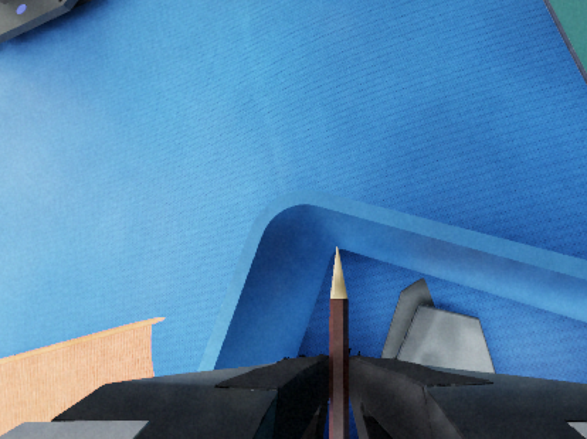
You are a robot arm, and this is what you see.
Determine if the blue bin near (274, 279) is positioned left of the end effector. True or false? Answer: true
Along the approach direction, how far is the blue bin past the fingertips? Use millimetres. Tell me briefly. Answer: The blue bin is 7 millimetres ahead.
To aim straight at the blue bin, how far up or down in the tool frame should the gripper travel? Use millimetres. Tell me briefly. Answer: Shift 31 millimetres up to line up.
